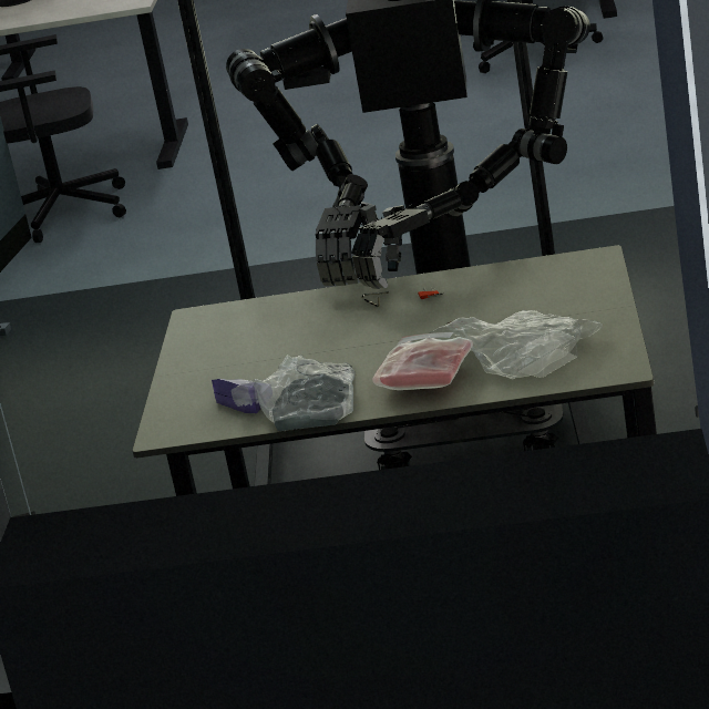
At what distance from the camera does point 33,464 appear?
Somewhere near 20 feet.
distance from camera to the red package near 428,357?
The red package near 428,357 sits about 15 feet away.
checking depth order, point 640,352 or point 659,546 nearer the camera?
I'd say point 659,546.
